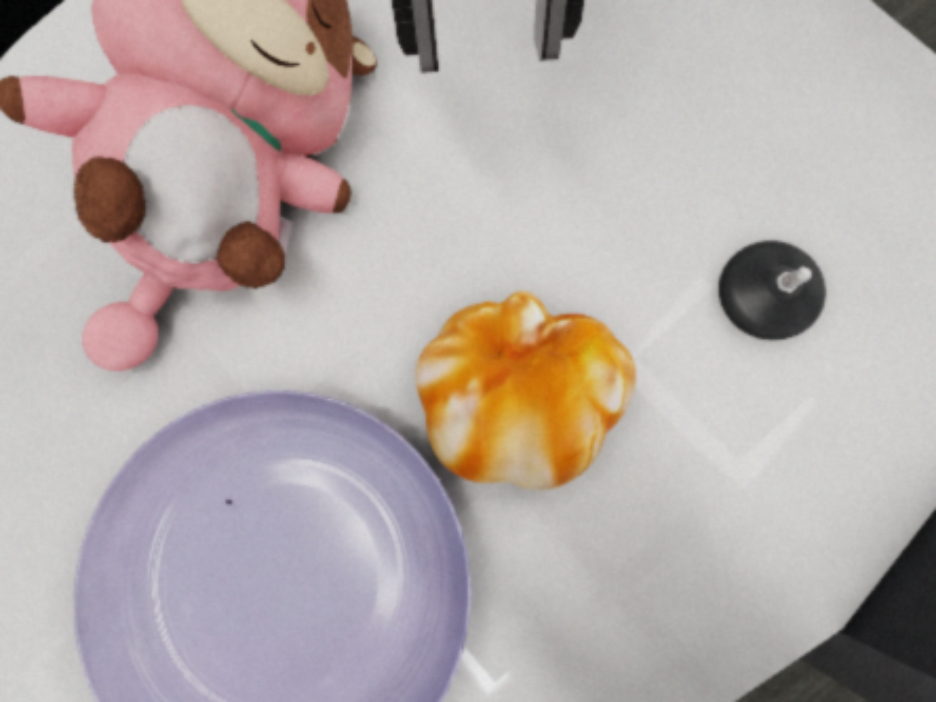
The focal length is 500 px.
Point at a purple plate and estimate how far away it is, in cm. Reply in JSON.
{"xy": [338, 561], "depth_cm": 27.0}
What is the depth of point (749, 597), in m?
0.266
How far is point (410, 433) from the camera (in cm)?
28.2
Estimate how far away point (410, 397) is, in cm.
28.4
